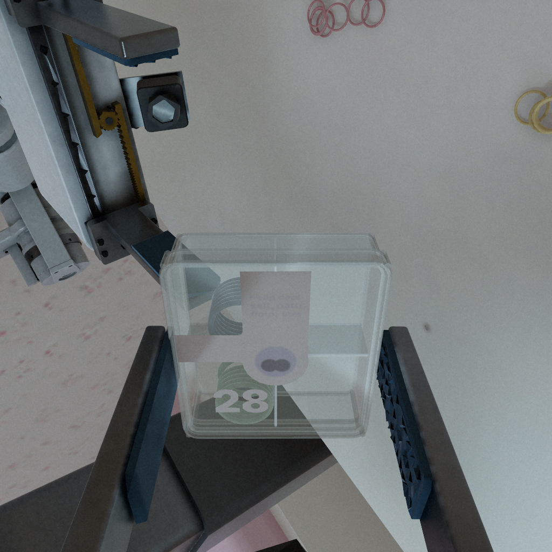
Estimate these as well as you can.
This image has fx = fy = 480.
Operator: Compare the depth of the spot at pixel <430, 497> and the spot at pixel <128, 96>. Which is farther?
Robot: The spot at pixel <128, 96>
Operator: Compare the depth of the spot at pixel <188, 346> and the spot at pixel <138, 188>. Which is farther?
Robot: The spot at pixel <138, 188>
Operator: Compare the depth of the spot at pixel <59, 96> and the spot at pixel <270, 458>. Which is farther?
Robot: The spot at pixel <270, 458>
Operator: Please report the distance between the lens and the spot at pixel <12, 176>. In centimetres, please.
Robot: 51.7 cm
Operator: Length of the straight line joining the spot at pixel <188, 346> and the spot at pixel <12, 176>? In centimetres, please.
Robot: 46.6 cm
